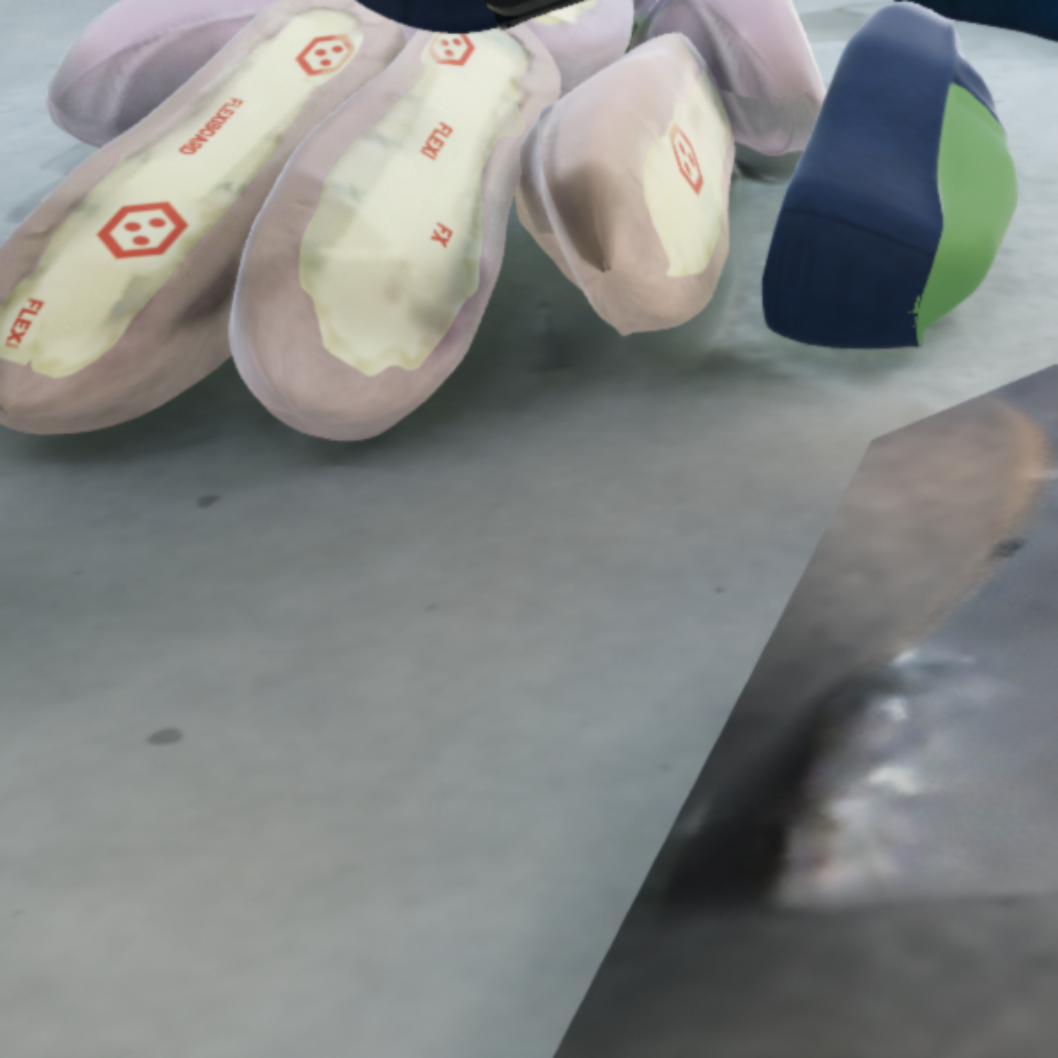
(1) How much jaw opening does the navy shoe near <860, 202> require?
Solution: About 84 millimetres.
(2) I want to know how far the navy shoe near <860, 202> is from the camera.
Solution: About 783 millimetres.
